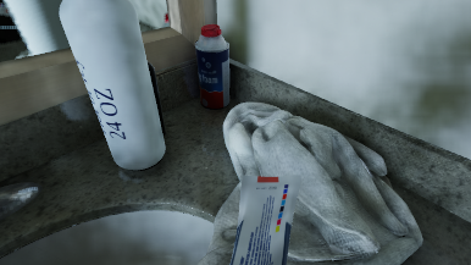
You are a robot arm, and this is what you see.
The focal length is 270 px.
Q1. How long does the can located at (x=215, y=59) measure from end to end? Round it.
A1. Looks like 14cm.

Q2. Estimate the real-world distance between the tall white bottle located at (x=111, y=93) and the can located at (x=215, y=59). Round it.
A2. My estimate is 22cm.

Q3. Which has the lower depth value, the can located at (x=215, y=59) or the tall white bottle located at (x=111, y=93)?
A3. It's the tall white bottle.

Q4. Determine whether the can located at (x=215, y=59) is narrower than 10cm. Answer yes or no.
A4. yes

